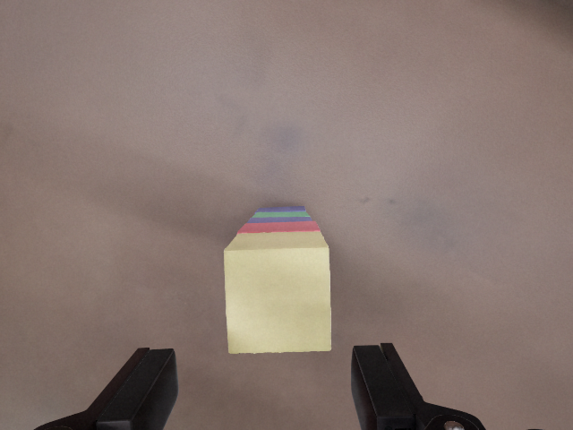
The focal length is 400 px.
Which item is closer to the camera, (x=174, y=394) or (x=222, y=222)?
(x=174, y=394)

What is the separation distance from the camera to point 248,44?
0.49 meters

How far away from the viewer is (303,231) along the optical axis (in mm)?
280

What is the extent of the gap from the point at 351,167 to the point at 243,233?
26.2 cm

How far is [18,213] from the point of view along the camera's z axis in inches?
20.24

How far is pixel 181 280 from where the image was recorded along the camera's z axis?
52.2 centimetres

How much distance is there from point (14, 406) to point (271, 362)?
14.00 inches

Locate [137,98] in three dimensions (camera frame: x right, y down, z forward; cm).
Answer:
(-18.6, -14.5, 49.8)

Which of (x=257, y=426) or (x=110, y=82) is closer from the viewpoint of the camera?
(x=110, y=82)

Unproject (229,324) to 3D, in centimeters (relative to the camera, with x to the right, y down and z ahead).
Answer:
(-3.2, 6.3, 22.8)

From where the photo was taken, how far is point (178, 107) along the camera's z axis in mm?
499

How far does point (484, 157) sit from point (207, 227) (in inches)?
14.31

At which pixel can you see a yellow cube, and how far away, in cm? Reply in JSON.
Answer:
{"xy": [286, 313], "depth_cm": 22.7}

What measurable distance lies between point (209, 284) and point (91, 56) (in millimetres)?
320

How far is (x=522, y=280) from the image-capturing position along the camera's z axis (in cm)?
52.0

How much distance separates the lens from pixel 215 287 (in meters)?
0.52

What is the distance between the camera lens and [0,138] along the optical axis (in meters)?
0.50

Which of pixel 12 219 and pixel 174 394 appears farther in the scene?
pixel 12 219

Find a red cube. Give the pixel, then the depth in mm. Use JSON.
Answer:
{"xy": [300, 226], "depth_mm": 305}
